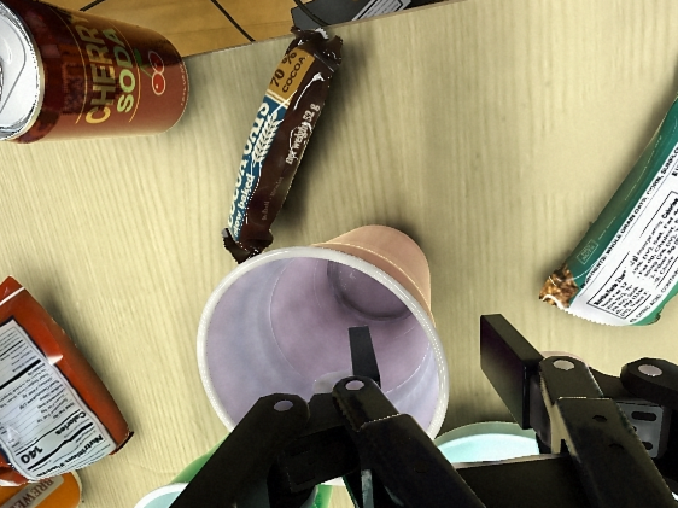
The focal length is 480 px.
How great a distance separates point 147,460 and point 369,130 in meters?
0.301

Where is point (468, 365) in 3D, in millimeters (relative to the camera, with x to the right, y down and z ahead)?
(75, 64, 279)

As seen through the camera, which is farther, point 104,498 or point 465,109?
point 104,498

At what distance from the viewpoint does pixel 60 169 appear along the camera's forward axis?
319mm

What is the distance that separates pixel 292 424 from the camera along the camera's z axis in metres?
0.109

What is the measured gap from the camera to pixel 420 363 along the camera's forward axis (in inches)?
8.10

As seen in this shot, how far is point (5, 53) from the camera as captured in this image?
0.186m

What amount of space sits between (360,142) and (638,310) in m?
0.159

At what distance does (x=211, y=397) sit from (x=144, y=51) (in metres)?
0.169

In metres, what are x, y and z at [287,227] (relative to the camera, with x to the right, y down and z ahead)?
(-0.030, -0.016, 0.286)

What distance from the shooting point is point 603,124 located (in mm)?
228

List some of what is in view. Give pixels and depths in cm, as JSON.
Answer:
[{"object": "green snack bar", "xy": [625, 246], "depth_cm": 21.6}, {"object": "red candy bag", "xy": [28, 398], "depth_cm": 32.2}, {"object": "dark red soda can", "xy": [30, 85], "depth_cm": 18.7}]

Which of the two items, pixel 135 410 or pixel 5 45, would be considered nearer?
pixel 5 45

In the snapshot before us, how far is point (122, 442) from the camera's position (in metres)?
0.354

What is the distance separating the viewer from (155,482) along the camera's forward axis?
14.78 inches

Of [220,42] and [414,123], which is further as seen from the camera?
[220,42]

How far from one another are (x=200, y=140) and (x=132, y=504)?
0.997 feet

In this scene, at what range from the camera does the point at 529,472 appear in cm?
9.1
